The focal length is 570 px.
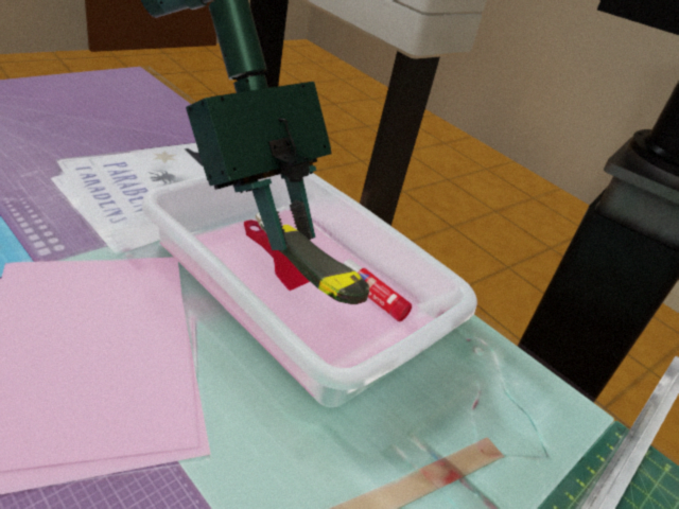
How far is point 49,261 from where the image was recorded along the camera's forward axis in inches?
29.25

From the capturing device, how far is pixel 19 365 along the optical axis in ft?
1.977

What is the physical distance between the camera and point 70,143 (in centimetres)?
98.9

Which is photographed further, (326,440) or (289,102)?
(289,102)

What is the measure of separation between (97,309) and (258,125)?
299 mm

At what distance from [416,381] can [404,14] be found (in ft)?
3.322

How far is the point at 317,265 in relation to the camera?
0.634 metres

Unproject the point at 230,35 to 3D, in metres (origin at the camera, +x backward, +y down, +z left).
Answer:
(-0.605, -0.233, 0.116)

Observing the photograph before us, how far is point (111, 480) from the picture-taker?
524 mm

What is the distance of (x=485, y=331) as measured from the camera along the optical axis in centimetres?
78.8

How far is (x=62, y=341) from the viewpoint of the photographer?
2.091 ft

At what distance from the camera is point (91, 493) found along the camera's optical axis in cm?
51.1

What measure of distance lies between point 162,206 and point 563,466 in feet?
1.964

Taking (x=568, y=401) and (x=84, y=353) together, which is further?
(x=568, y=401)

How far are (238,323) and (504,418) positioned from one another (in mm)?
341

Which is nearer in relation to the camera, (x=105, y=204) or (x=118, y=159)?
(x=105, y=204)

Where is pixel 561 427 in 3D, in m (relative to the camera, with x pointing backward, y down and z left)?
(-0.672, 0.205, -0.263)
